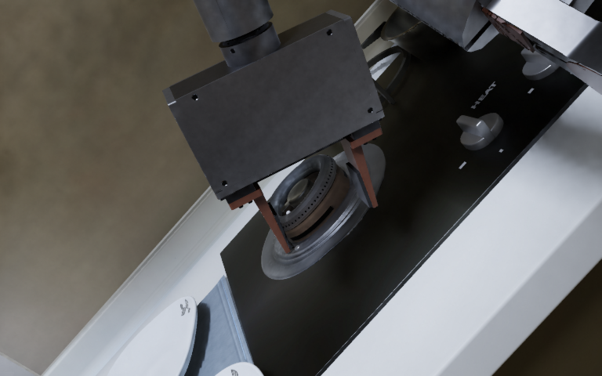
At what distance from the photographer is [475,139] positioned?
0.568 metres

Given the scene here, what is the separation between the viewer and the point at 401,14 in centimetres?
82.6

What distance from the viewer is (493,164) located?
53.8cm

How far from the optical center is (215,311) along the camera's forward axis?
78.8cm

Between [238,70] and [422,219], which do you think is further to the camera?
[422,219]

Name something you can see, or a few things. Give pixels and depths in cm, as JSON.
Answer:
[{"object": "pot support", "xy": [393, 50], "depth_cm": 87.4}, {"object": "stove burner", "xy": [317, 190], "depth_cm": 68.4}]

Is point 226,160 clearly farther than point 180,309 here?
No

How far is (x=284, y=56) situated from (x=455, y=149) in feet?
0.792

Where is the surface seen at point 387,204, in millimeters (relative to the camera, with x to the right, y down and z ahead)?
(89, 17, 632)

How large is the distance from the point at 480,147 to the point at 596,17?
16.2cm

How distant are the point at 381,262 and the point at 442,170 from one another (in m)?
0.110

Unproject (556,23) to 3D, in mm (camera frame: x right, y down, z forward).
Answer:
(114, -74, 274)

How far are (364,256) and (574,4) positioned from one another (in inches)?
14.12

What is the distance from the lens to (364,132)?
477mm

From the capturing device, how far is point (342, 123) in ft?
1.526

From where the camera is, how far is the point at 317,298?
0.614 m

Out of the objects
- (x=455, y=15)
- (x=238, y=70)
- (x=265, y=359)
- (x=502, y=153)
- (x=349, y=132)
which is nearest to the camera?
(x=455, y=15)

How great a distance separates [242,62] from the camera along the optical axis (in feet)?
1.412
